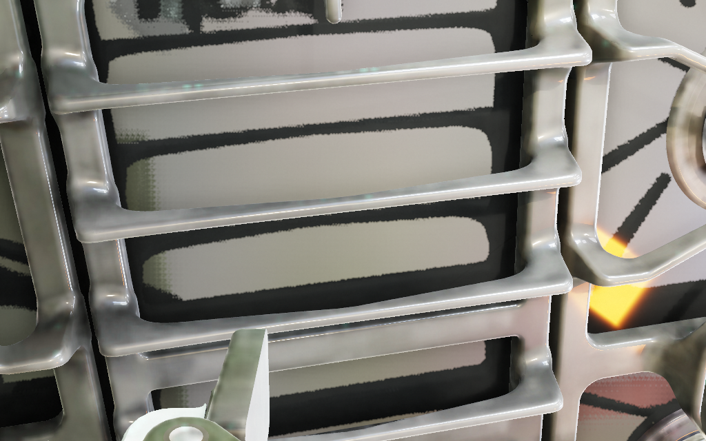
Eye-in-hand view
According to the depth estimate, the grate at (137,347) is 31.6 centimeters from the camera.
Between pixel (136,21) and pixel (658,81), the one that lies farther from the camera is pixel (658,81).
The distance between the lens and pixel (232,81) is 28.6 centimeters.
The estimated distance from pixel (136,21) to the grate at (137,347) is 13.0 centimeters.
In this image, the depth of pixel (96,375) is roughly 35.8 centimeters.
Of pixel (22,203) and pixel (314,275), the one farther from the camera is pixel (314,275).
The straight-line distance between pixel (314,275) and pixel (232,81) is 12.4 centimeters.
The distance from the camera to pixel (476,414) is 36.9 centimeters.
